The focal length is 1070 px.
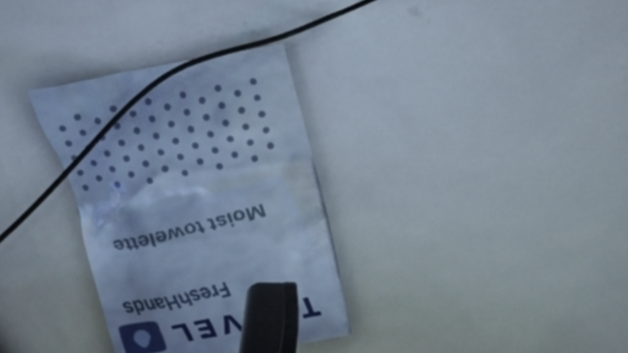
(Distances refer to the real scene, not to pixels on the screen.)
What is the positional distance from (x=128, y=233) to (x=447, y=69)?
0.086m

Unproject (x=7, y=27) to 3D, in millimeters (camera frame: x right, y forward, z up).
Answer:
(-71, 249, 35)

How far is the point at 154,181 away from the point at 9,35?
4.8 cm

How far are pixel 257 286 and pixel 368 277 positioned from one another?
11.2 cm

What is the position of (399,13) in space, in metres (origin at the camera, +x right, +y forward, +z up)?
(0.020, 0.245, 0.037)

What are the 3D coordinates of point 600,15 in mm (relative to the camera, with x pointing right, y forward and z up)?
(65, 243, 36)

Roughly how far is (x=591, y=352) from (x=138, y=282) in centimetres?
11.4

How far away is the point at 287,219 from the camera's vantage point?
259 mm

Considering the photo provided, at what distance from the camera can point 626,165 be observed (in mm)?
254

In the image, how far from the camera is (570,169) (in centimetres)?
25.5

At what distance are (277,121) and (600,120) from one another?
7.5 centimetres

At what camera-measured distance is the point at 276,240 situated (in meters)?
0.259

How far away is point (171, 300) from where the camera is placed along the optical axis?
0.264 meters

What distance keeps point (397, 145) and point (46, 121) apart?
0.083 m

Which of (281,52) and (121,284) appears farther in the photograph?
(121,284)

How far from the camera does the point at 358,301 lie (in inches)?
10.54

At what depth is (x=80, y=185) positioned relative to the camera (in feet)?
0.849

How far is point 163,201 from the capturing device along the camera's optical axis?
0.841 ft

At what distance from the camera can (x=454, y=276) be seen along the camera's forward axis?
265 millimetres
